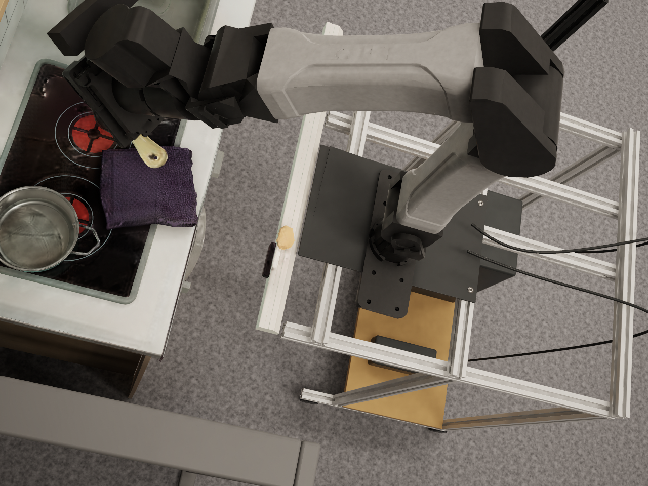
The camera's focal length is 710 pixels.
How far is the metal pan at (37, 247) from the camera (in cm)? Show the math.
Actual size: about 9.4 cm
Edge pixels: (50, 188), (50, 268)
Apparent size = 268 - 188 = 80 px
Depth = focal length * actual size / apparent size = 710 * 9.4 / 80 = 83.4 cm
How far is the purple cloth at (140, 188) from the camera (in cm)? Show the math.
Actual size: about 11.3 cm
Edge pixels: (99, 191), (194, 185)
Apparent size = sqrt((194 - 99)^2 + (191 - 185)^2) = 95 px
Depth = focal length * actual size / apparent size = 710 * 11.3 / 95 = 84.5 cm
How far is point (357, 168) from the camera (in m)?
0.975
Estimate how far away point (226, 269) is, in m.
1.552
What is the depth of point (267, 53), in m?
0.602
